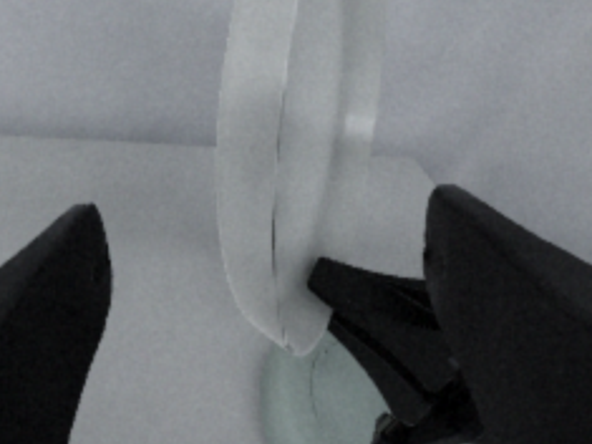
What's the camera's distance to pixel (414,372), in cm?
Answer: 24.7 cm
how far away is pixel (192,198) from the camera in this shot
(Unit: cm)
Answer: 52.8 cm
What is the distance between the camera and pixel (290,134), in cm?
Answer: 20.9 cm
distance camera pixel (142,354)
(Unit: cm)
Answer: 39.6 cm
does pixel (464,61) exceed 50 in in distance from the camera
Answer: no
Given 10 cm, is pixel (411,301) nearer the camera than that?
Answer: no
